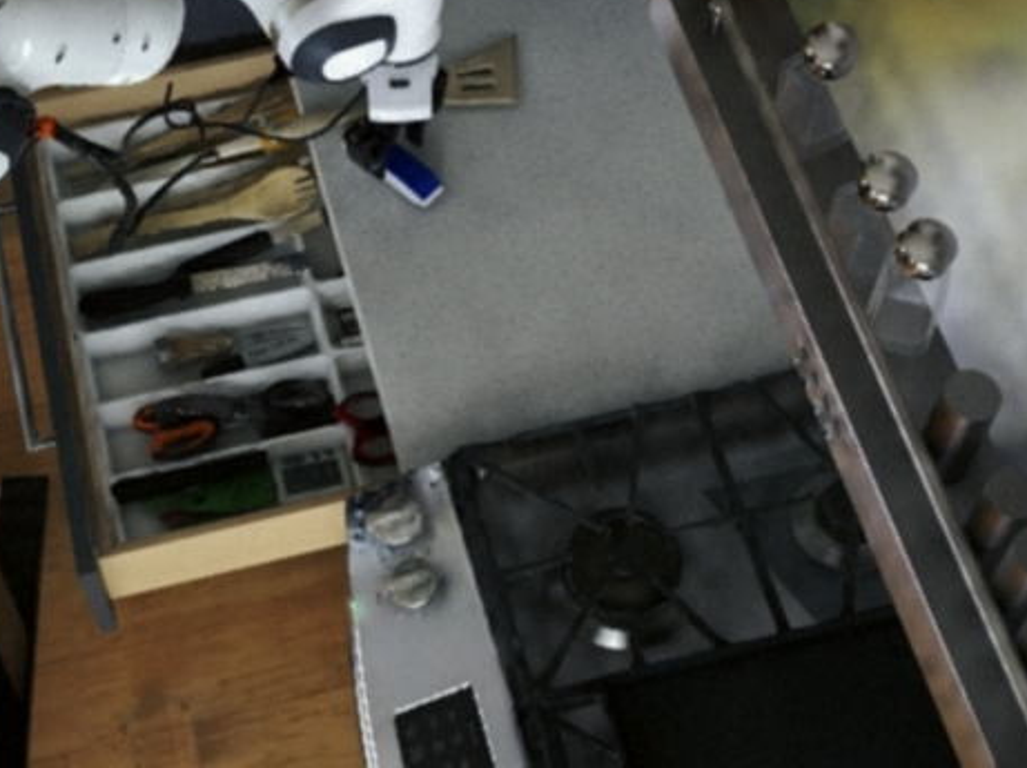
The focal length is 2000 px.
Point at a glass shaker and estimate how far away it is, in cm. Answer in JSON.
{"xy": [903, 326], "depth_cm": 117.3}
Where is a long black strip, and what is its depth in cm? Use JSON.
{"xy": [134, 486], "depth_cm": 218.4}
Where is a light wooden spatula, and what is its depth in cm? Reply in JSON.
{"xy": [500, 87], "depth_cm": 231.6}
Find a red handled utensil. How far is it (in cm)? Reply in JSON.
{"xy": [362, 426], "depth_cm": 220.0}
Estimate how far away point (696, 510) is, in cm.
206.6
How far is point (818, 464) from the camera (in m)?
2.092
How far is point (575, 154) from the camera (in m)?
2.271
